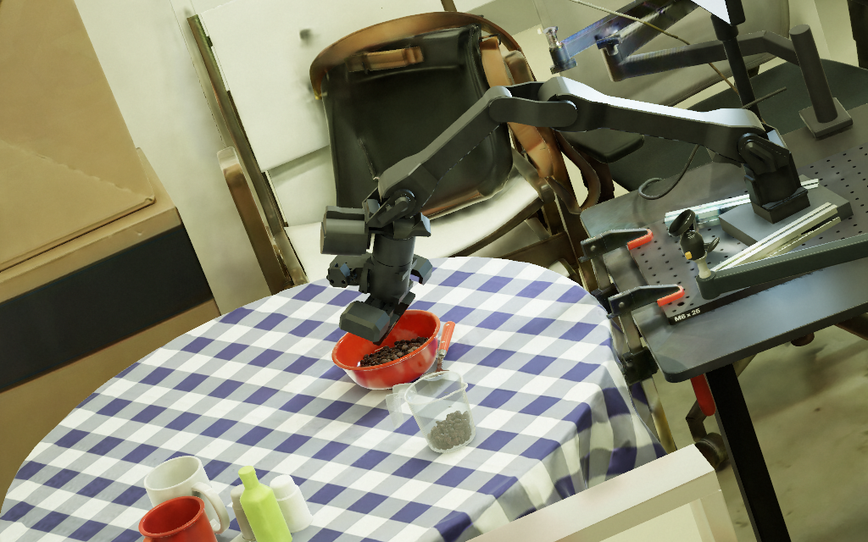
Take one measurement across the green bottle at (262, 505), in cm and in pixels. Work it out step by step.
Actual size ≈ 4.5 cm
Edges: (245, 513), (276, 500)
Apparent size = √((276 − 245)² + (513 − 500)²) = 34 px
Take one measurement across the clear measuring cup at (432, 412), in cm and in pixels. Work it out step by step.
Actual size ≈ 10.8 cm
Edges: (421, 377), (445, 452)
Apparent size = √((445 − 421)² + (452 − 377)²) = 79 px
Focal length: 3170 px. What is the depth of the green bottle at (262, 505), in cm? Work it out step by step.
Distance from the camera = focal length × actual size ÷ apparent size = 3170 × 4.5 ÷ 34 = 419.6 cm
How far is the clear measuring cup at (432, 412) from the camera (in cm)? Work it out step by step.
Distance from the camera = focal length × actual size ÷ apparent size = 3170 × 10.8 ÷ 79 = 433.4 cm
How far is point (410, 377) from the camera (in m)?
4.453
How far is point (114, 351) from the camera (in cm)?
534.4
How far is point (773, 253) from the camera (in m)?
4.349
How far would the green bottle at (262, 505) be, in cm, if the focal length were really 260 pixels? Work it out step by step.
Distance from the camera = focal length × actual size ÷ apparent size = 260 × 4.5 ÷ 34 = 34.4 cm
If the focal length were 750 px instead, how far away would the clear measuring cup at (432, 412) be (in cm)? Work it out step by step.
Distance from the camera = focal length × actual size ÷ apparent size = 750 × 10.8 ÷ 79 = 102.5 cm
